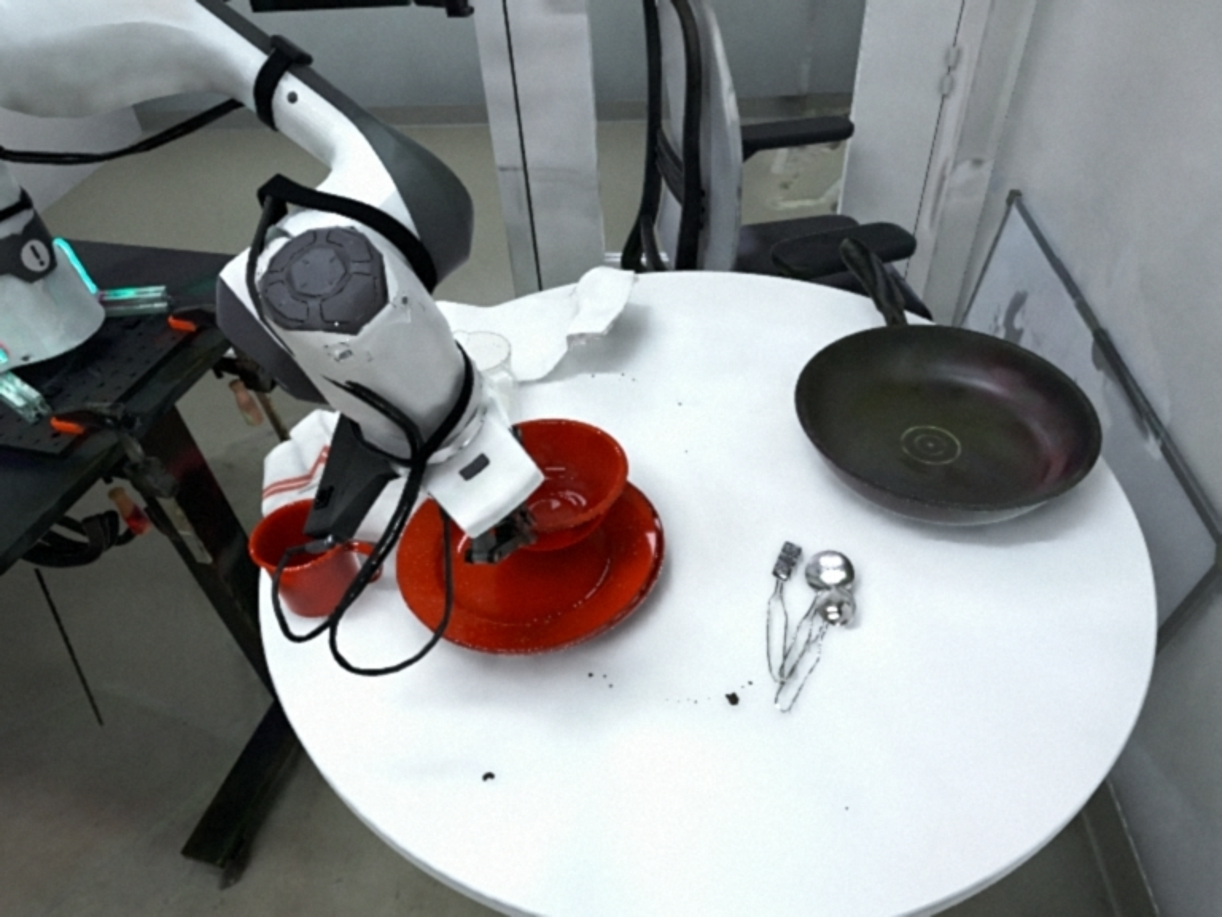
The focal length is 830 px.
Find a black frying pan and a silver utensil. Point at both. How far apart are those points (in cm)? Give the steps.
Black frying pan: pixel (893, 400), depth ≈ 99.4 cm
Silver utensil: pixel (812, 567), depth ≈ 80.6 cm
Gap across the image ≈ 22.7 cm
Depth gap = 99.4 - 80.6 = 18.8 cm
Total distance = √(gap across the image² + depth gap²) = √(22.7² + 18.8²) = 29.5 cm
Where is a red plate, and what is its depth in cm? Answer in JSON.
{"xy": [661, 554], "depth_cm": 80.2}
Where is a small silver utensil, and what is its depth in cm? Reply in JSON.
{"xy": [829, 600], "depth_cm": 77.4}
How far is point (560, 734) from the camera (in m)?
0.701
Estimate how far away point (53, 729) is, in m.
1.566
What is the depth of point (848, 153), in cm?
185.1
